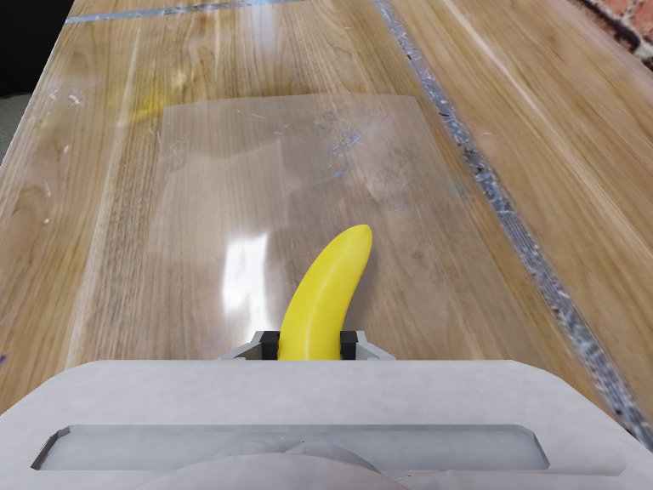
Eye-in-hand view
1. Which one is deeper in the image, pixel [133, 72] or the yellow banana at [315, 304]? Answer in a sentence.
Pixel [133, 72] lies farther out.
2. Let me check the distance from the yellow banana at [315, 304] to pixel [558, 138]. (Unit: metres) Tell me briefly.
Close to 0.318 m.
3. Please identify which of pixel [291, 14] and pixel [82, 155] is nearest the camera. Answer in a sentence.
The nearer one is pixel [82, 155].
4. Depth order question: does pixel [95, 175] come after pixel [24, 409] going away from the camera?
Yes
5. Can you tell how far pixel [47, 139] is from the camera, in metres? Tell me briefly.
Depth: 0.318 m.
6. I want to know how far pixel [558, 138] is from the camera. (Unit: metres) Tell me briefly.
0.311 m or so.
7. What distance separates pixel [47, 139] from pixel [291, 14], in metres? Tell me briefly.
About 0.353 m.
